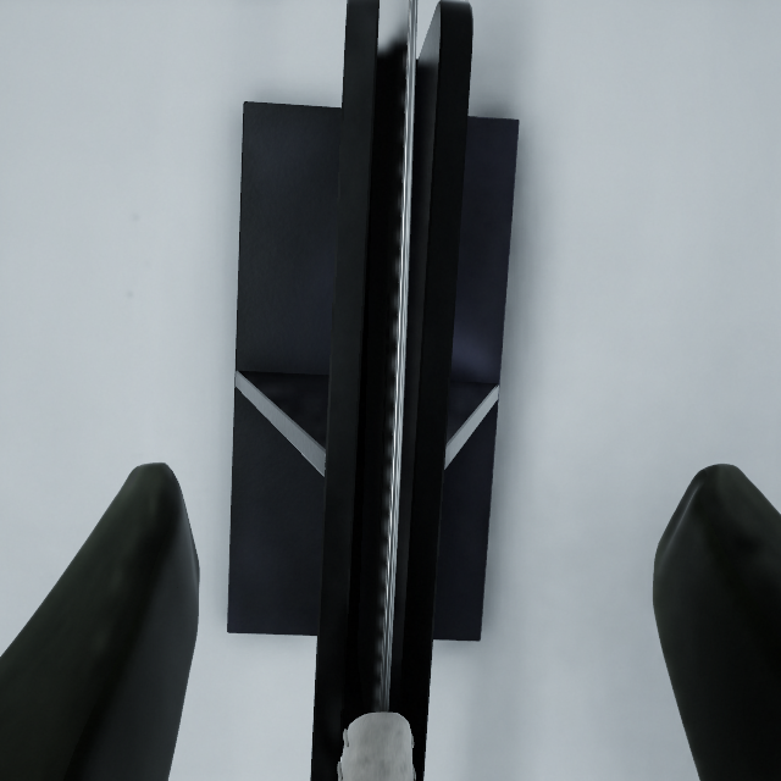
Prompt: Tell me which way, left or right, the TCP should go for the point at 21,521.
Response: Left.

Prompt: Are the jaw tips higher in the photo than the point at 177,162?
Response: No.

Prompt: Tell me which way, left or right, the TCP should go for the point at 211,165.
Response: Left.

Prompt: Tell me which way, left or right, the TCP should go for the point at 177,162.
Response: Left.

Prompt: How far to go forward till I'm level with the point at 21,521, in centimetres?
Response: 11.0 centimetres.

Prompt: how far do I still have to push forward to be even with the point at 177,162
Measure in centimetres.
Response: 16.7 centimetres.

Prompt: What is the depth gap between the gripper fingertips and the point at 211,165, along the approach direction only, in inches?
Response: 6.6 inches.

